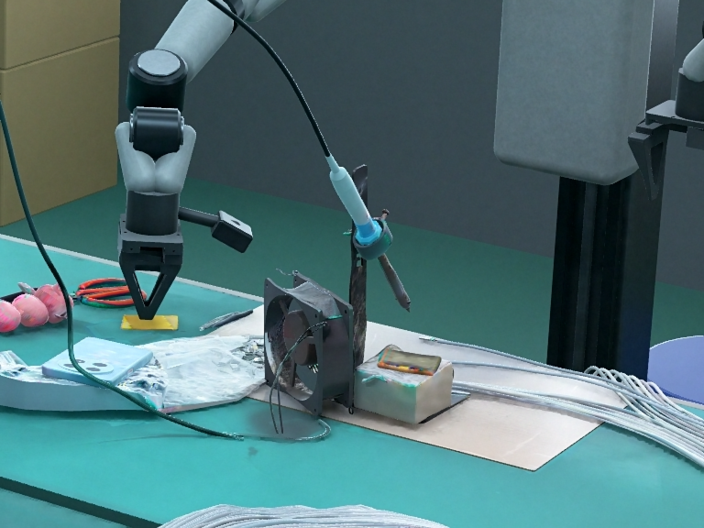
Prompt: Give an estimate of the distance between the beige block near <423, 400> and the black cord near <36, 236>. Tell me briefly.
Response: The distance is about 1.4 ft.

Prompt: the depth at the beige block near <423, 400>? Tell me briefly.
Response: Depth: 9.1 ft.

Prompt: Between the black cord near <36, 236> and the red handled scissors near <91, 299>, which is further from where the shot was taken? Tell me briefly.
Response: The red handled scissors, I'd say.

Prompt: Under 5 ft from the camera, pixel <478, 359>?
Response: no

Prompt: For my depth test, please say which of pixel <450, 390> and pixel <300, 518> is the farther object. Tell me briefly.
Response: Pixel <450, 390> is further.

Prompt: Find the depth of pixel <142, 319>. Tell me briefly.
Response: 9.9 ft or so.

